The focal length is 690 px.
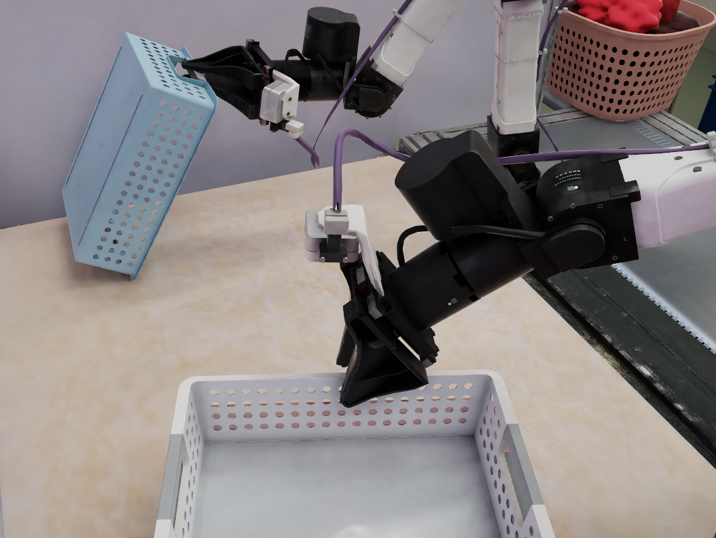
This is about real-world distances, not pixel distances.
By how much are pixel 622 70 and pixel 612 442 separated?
0.83 metres

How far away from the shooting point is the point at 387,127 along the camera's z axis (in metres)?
1.33

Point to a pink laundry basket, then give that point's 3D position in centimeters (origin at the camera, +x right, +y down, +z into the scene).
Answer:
(618,40), at (49.2, -43.1, 131.8)

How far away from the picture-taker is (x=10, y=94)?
101.4cm

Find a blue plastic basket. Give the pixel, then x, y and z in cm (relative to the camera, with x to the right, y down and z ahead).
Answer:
(97, 198), at (-34.0, -9.2, 89.8)

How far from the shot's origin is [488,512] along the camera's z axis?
0.62 meters

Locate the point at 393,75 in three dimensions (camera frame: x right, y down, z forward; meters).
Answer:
(0.048, -0.263, 0.944)

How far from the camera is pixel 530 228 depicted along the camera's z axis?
1.747ft

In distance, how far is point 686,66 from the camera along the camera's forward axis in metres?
1.41

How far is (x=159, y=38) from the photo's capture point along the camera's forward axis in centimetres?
105.6

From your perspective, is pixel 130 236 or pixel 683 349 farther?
pixel 130 236

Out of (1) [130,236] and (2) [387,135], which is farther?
(2) [387,135]

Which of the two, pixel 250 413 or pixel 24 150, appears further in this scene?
pixel 24 150

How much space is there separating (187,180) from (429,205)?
790 millimetres

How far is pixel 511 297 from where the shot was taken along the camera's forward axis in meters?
0.98

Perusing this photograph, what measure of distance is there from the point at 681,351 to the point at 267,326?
54.1cm

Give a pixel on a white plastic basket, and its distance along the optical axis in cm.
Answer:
(320, 505), 62.1 cm

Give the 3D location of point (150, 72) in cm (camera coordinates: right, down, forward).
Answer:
(-25.8, -24.5, 85.8)

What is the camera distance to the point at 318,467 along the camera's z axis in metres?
0.65
